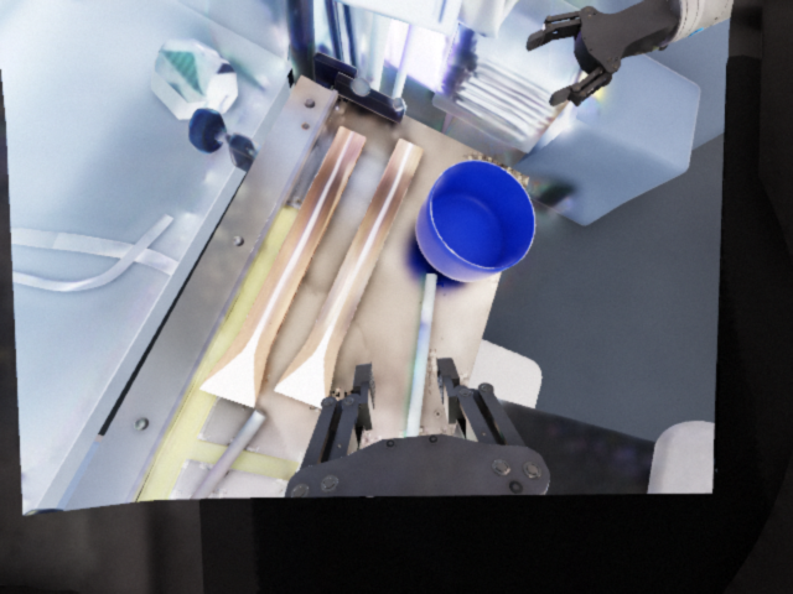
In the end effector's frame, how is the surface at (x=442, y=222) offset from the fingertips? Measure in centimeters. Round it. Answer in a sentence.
Go 6 cm to the right, 2 cm up and 24 cm forward.
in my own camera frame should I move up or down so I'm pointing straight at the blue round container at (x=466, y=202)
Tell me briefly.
Should be up.
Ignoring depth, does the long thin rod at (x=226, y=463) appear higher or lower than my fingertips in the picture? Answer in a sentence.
In the picture, the long thin rod at (x=226, y=463) appears lower than the fingertips.
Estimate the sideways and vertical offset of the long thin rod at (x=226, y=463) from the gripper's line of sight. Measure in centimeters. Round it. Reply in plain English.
16 cm to the left and 15 cm down to line up with the long thin rod at (x=226, y=463).
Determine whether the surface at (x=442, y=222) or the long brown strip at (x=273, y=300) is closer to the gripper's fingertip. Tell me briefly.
Looks like the long brown strip at (x=273, y=300).
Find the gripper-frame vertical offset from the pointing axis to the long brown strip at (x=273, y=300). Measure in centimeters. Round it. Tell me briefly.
Go 3 cm down.
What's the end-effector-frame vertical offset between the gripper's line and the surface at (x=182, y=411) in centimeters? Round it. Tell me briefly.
Move 12 cm down.
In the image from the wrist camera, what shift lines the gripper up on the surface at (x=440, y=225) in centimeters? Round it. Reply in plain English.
Needs 6 cm to the right and 2 cm up to point at the surface at (x=440, y=225).
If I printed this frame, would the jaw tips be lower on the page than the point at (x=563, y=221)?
Yes.
